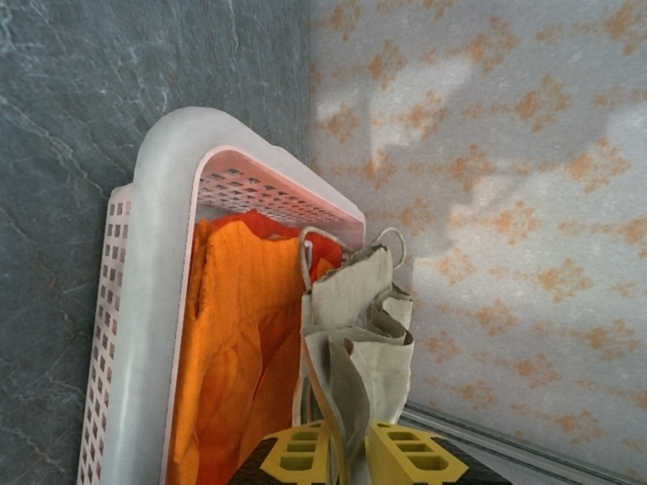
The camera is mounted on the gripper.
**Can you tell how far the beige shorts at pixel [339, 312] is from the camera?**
5.6 inches

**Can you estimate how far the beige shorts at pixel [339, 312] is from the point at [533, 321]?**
13.6 inches

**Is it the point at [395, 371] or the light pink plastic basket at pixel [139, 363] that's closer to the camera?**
the light pink plastic basket at pixel [139, 363]

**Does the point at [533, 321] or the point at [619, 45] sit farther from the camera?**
the point at [533, 321]

